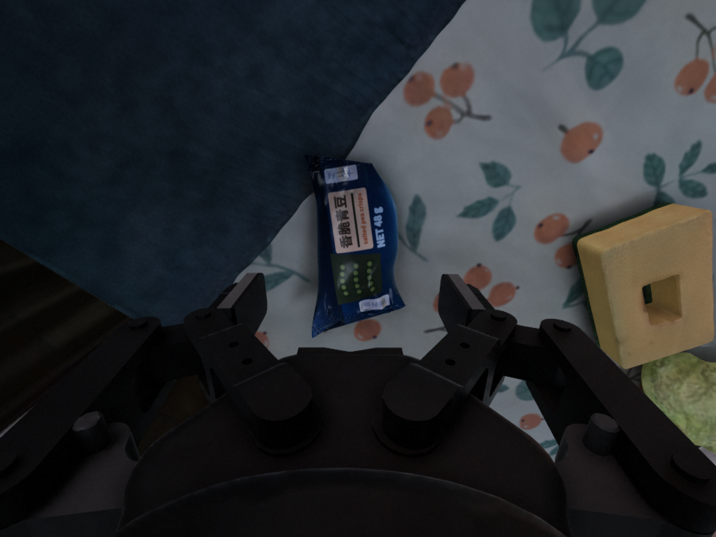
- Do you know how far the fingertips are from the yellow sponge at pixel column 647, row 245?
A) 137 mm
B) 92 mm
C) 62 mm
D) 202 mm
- D) 202 mm
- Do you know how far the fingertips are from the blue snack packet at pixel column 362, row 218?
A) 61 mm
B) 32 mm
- A) 61 mm
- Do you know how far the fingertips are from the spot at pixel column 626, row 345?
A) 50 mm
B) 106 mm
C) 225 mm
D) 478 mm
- C) 225 mm
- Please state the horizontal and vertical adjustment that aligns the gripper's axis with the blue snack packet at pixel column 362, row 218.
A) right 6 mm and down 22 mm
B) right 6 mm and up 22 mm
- B) right 6 mm and up 22 mm
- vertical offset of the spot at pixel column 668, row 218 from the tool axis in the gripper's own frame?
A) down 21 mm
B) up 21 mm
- B) up 21 mm
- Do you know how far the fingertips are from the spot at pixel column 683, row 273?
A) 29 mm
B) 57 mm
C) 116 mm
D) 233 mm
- D) 233 mm
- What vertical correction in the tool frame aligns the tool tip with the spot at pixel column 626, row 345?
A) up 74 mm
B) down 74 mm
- B) down 74 mm
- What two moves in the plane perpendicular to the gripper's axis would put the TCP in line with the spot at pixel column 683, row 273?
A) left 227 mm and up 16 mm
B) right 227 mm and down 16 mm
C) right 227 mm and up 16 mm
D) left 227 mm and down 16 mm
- B) right 227 mm and down 16 mm
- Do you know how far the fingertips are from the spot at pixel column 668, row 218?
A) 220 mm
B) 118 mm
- A) 220 mm
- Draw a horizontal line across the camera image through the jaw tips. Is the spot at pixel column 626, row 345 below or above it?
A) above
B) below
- B) below
